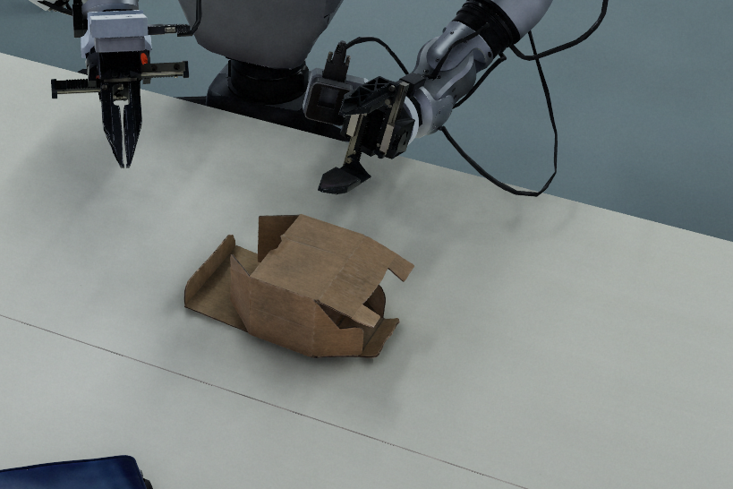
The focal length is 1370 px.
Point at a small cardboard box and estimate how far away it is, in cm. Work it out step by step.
Location: (295, 309)
Edges: (277, 344), (323, 221)
Size in the image = sqrt((323 - 277)^2 + (344 - 221)^2) = 131 px
Real size ≈ 12.0 cm
Distance from the camera = focal length * real size / size in the image = 1370 * 12.0 / 131 = 125.5 cm
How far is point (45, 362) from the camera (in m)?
1.180
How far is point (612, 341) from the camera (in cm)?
120.9
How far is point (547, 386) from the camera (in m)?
1.164
